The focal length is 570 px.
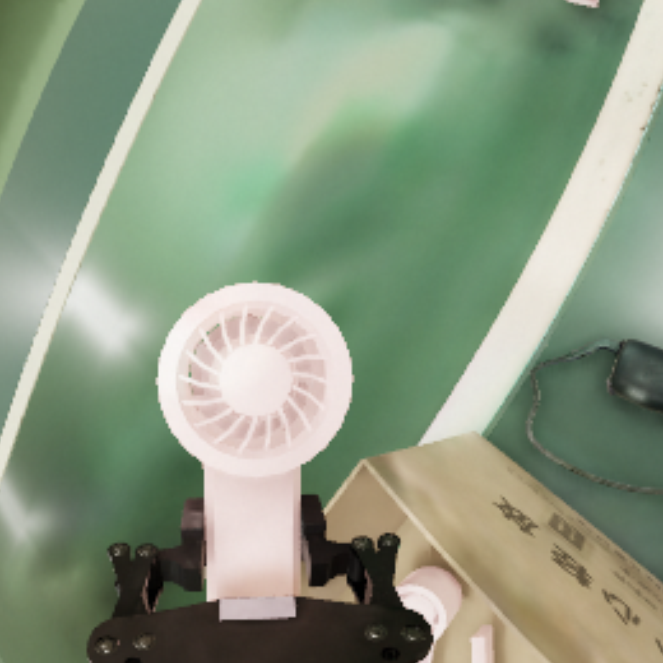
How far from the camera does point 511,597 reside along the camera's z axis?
0.263m

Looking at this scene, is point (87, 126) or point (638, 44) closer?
point (638, 44)

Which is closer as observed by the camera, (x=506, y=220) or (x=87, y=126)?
(x=506, y=220)

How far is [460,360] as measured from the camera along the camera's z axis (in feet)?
1.688

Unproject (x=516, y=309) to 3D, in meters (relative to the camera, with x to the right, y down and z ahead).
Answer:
(0.164, -0.017, 0.488)

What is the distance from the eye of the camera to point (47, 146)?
87.0 cm

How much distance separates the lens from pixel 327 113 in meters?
0.594

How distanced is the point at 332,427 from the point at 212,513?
53mm

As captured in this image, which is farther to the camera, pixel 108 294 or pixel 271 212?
pixel 108 294

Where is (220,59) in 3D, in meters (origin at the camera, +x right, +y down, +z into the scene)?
(-0.137, -0.356, 0.677)

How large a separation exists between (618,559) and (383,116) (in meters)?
0.469

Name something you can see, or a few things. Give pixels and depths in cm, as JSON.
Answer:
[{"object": "black screwdriver cord", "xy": [592, 348], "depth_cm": 43.4}, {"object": "fan housing", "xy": [302, 401], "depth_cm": 19.7}, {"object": "black electric screwdriver", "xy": [656, 386], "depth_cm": 39.1}]

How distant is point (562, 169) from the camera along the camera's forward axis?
47.1cm

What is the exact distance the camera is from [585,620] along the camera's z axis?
279 mm

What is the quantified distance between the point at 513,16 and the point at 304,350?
1.549 feet

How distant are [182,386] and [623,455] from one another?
1.329 ft

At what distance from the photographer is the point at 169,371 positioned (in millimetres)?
166

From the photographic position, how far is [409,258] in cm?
54.3
